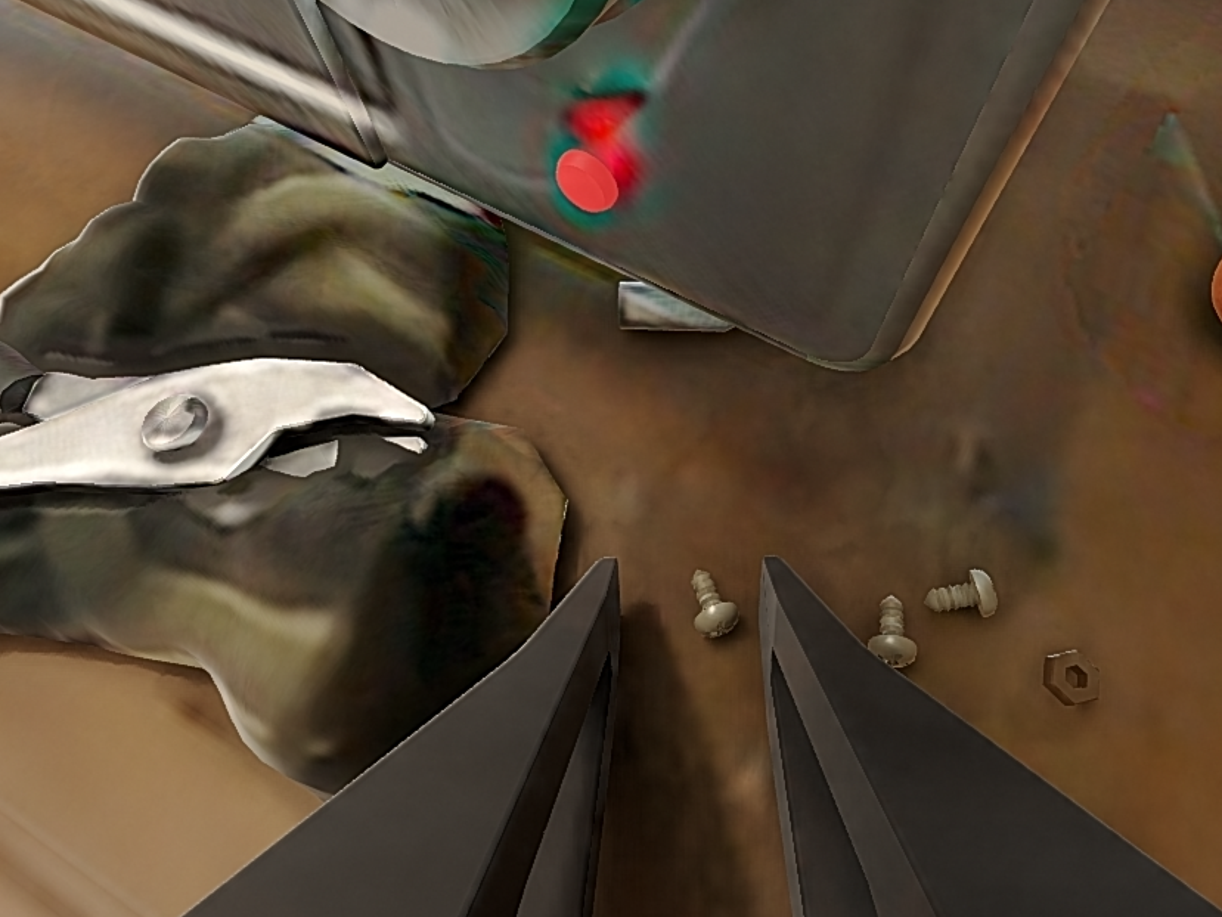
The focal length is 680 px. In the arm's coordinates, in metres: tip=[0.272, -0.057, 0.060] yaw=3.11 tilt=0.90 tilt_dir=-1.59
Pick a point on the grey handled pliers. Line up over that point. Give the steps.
Grey handled pliers: at (191, 411)
Spot straight below the gripper: (689, 593)
Error right in the image ≈ -0.084 m
Error up in the image ≈ 0.026 m
Image right, in the arm's axes = (cos(yaw), sin(yaw)) = (cos(3.11), sin(3.11)) = (-1.000, 0.032)
Image up, in the arm's axes = (-sin(yaw), cos(yaw)) = (-0.032, -1.000)
Move = error right × image right + error up × image up = -0.084 × (-1.000, 0.032) + 0.026 × (-0.032, -1.000) = (0.083, -0.029) m
Goal = tip + move = (0.272, -0.057) + (0.083, -0.029) = (0.355, -0.086) m
Length of the move = √(0.083² + (-0.029)²) = 0.088 m
Already lined up (within 0.02 m)? 0.088 ≥ 0.02, so no
